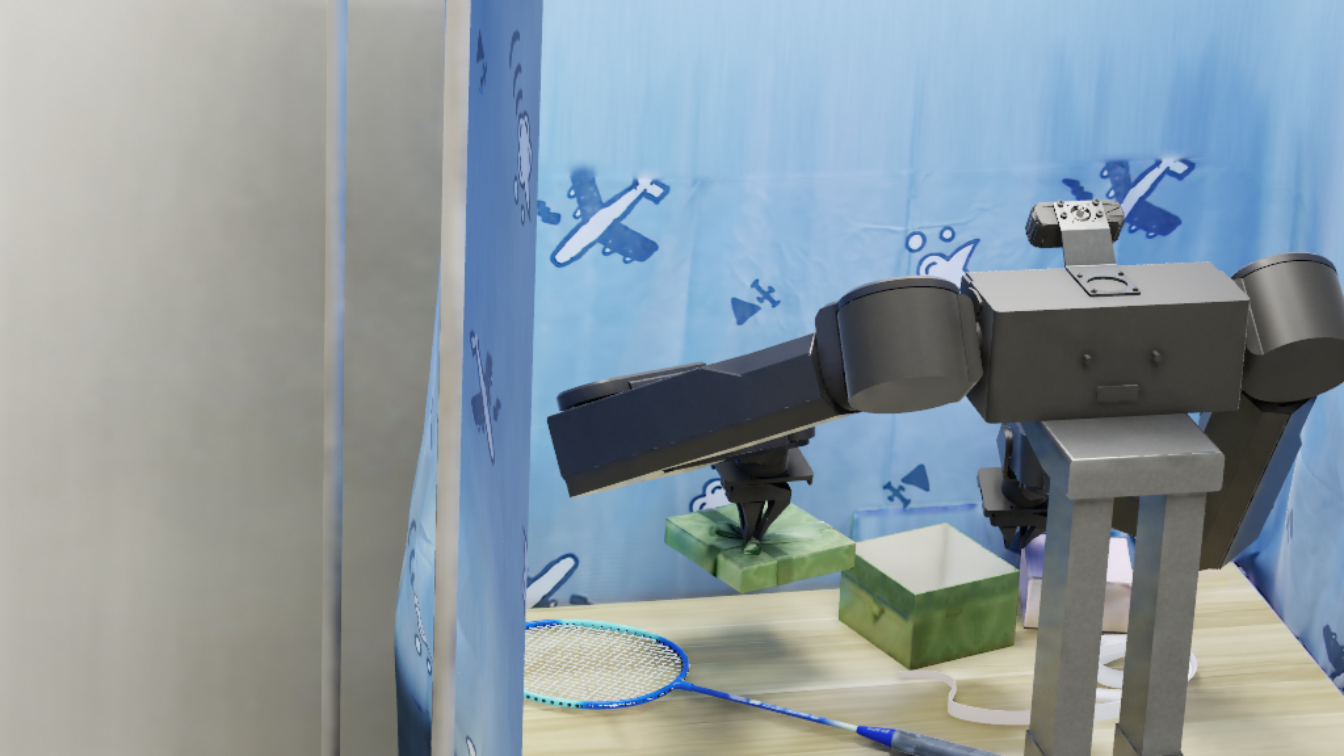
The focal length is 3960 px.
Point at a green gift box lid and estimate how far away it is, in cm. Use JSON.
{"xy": [748, 566], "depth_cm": 430.6}
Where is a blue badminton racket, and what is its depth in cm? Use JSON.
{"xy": [928, 748], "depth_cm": 425.1}
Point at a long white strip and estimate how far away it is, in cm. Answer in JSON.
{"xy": [988, 714], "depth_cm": 434.7}
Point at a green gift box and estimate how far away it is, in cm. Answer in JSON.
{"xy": [889, 591], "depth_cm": 447.3}
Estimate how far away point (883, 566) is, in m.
4.585
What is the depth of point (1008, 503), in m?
4.536
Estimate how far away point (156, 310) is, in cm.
464.1
